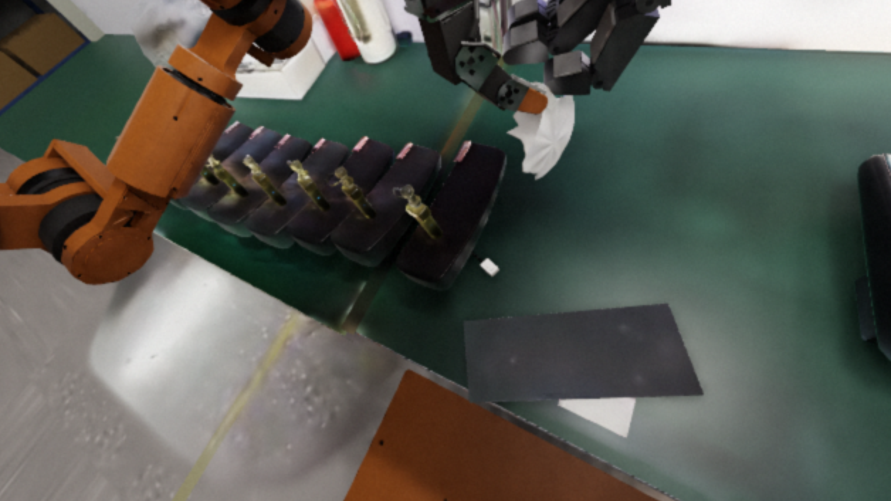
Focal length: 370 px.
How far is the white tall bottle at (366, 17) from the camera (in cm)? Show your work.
True span ≈ 8.1 cm
Edge pixels: (346, 25), (387, 10)
Apparent span = √((387 − 346)² + (25 − 10)²) = 44 px
Distance = focal length × true span / apparent span = 370 × 8.1 / 44 = 68.1 cm
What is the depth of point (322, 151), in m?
0.567
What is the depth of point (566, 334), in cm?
36.4
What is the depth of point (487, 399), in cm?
35.5
